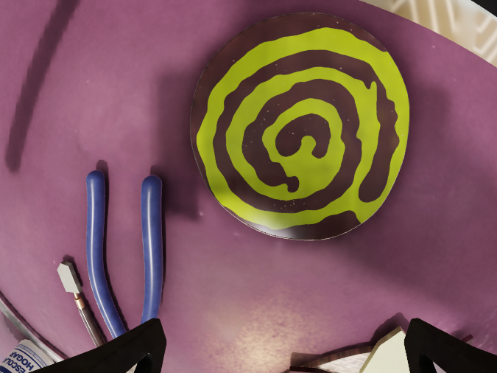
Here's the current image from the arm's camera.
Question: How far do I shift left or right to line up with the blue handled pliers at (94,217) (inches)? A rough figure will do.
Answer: 4 inches to the left, more or less.

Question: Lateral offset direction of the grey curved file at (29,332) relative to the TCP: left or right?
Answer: For the grey curved file at (29,332), it's left.

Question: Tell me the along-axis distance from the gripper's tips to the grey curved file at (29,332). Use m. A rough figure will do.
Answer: Looks like 0.06 meters.

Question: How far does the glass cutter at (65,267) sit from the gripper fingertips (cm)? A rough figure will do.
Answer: 16 centimeters in a straight line.

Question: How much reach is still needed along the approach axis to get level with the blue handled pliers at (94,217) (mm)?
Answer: That'd be 51 millimeters.

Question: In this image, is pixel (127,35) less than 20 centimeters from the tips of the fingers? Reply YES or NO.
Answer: YES

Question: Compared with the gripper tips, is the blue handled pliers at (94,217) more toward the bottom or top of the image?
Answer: The blue handled pliers at (94,217) is nearer the top of the image than the gripper tips.

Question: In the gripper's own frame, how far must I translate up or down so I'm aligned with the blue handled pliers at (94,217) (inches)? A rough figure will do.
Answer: The gripper should go 1 inch up.

